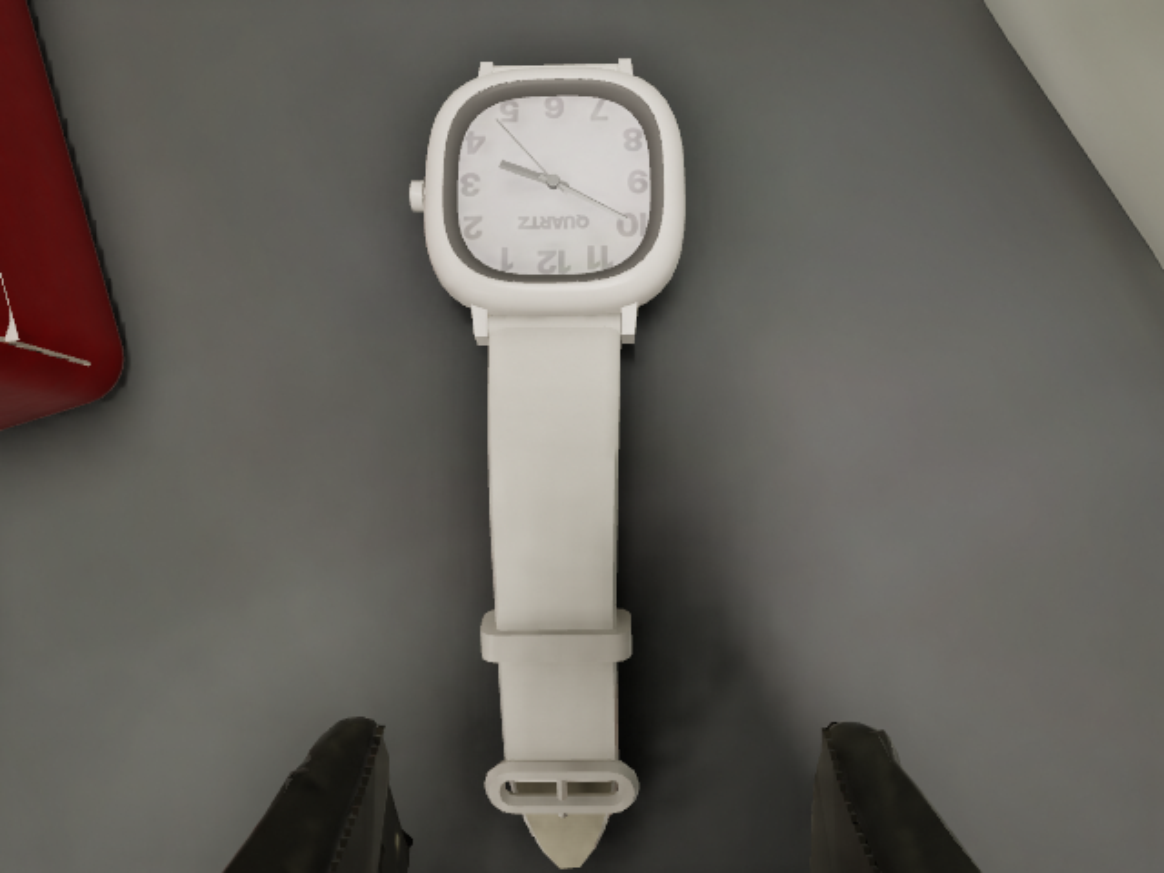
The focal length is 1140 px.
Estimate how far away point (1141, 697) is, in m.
0.156
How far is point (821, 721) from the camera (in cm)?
15.7
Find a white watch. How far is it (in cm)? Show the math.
Position in the image: (584, 206)
Edge pixels: (544, 65), (565, 867)
Size in pixels = √((565 − 544)² + (867 − 65)²) = 802 px
True size ≈ 10.5 cm
Depth = focal length × true size ÷ size in pixels = 1140 × 10.5 ÷ 802 = 14.9 cm
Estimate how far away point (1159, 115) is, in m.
0.139
